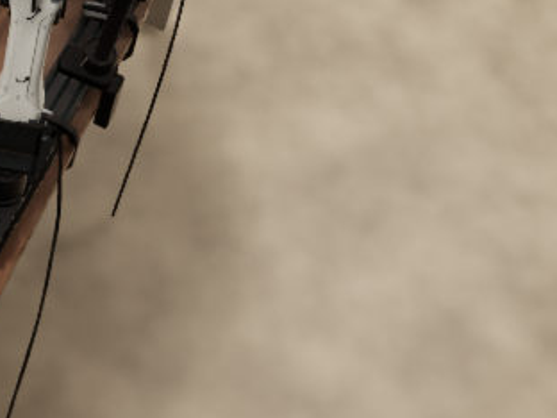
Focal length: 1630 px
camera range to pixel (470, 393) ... 3.0 m
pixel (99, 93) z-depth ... 2.3 m
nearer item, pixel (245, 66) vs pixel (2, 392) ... pixel (2, 392)
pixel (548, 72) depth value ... 3.5 m
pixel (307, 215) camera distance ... 3.2 m
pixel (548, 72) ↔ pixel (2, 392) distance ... 1.4 m
